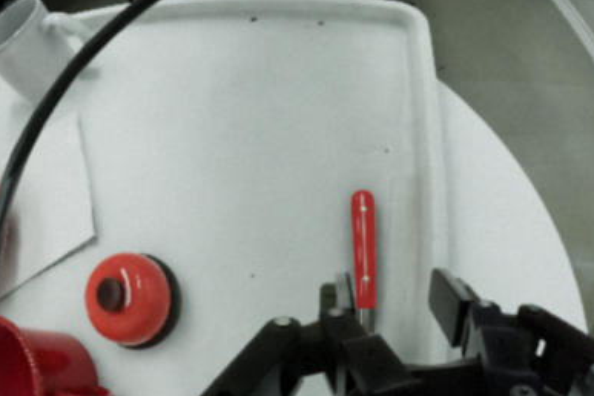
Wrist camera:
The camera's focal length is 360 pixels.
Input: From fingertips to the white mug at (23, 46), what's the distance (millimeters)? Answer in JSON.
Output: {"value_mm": 367}
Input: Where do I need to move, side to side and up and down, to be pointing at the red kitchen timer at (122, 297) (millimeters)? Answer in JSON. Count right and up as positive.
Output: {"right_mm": -156, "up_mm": -21}
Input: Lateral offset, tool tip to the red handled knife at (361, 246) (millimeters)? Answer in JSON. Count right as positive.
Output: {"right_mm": -5}
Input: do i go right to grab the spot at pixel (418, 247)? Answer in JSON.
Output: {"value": true}
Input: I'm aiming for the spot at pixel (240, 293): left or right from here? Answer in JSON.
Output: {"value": "left"}
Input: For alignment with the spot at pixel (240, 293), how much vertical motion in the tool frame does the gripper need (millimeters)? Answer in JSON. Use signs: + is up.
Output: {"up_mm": -37}
